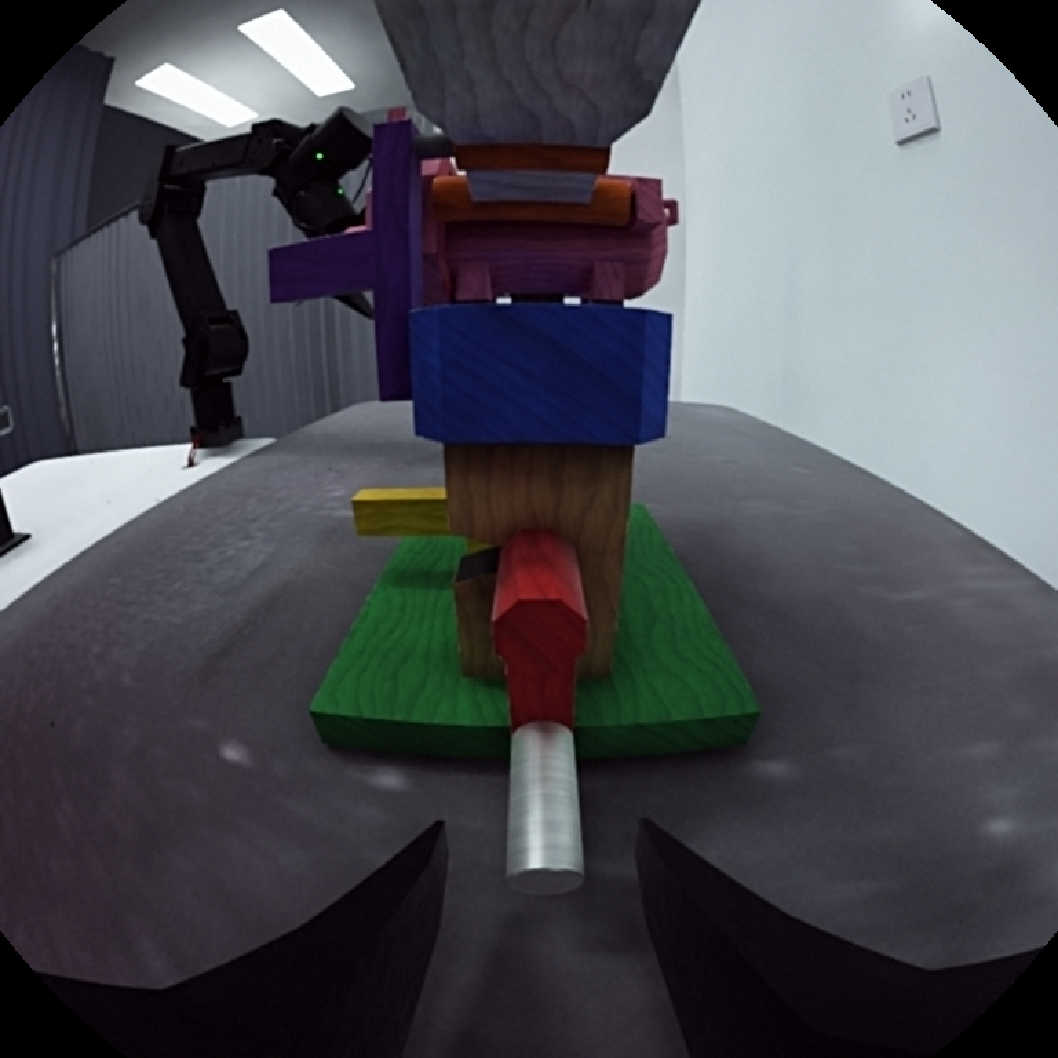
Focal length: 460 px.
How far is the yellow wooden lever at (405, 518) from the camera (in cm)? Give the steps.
True size ≈ 1.8 cm
Edge pixels: (405, 489), (405, 535)
Size in pixels = 535 - 489 = 46 px
Depth = focal length * true size / size in pixels = 460 * 1.8 / 46 = 18.0 cm
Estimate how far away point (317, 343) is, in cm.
107.0
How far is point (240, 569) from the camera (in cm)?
21.8
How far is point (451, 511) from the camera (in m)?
0.109
